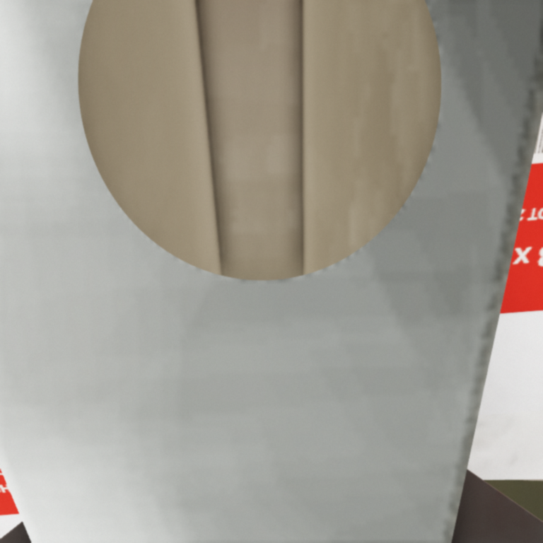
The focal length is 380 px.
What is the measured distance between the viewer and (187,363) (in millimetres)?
20

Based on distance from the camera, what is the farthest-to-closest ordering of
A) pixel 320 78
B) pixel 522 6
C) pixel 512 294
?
pixel 512 294, pixel 320 78, pixel 522 6

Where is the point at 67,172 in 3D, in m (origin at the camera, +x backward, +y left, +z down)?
(-0.016, 0.009, -0.004)

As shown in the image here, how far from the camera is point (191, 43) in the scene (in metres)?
0.095

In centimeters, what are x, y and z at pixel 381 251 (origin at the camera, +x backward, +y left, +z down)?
(-1.8, -0.5, -0.1)

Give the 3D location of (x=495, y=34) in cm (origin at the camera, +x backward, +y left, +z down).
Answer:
(-1.4, -0.8, -0.9)

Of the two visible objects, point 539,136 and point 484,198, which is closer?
point 484,198

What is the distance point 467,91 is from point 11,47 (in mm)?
18

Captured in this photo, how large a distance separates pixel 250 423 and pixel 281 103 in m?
0.111

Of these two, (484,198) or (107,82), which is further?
(107,82)

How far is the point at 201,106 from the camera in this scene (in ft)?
0.348

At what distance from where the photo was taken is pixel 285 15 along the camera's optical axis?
10.7cm

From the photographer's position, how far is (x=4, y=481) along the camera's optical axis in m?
0.172

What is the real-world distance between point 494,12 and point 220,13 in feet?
0.371

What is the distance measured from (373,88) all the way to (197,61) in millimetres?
79

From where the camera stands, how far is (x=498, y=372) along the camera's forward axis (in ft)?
0.508

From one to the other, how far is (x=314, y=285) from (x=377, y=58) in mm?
32

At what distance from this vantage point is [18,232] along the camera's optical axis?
0.055ft

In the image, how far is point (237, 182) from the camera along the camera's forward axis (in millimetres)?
124

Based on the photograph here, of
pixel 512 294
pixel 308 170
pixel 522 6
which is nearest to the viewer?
pixel 522 6

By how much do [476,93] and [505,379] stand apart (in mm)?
174

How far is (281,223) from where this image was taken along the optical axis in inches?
5.09
